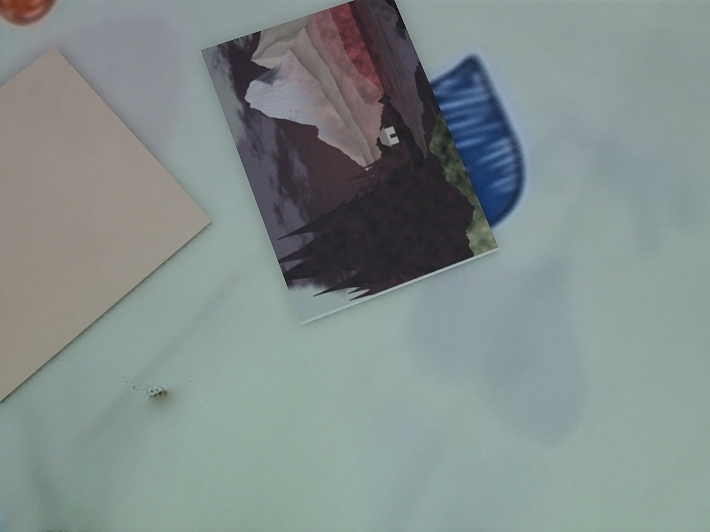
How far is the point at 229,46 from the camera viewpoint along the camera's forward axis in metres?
0.224

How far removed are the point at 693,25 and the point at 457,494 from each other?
0.235 meters

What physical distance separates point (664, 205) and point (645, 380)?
77 millimetres

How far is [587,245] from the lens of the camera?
22.1 centimetres

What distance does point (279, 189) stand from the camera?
0.216 m

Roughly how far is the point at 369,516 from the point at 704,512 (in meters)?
0.136

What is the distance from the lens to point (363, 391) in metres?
0.209

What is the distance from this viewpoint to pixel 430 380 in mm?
210

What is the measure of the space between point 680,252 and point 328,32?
0.597 ft

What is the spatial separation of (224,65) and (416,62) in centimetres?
8.4

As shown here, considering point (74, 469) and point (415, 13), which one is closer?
point (74, 469)

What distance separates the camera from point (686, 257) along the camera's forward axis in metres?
0.222

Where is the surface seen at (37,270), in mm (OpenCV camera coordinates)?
(-129, 2, 208)

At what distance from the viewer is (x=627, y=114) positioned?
0.230 metres

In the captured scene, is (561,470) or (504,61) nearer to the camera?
(561,470)

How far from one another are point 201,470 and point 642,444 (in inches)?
7.06

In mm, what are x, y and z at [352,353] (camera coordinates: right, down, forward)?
(-1, 36, 211)

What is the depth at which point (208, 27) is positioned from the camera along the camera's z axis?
228 mm

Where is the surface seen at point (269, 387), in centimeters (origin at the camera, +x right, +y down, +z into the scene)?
(-3.5, 4.9, 20.8)

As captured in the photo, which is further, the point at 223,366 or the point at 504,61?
the point at 504,61

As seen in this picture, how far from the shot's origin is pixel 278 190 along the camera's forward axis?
0.709 feet
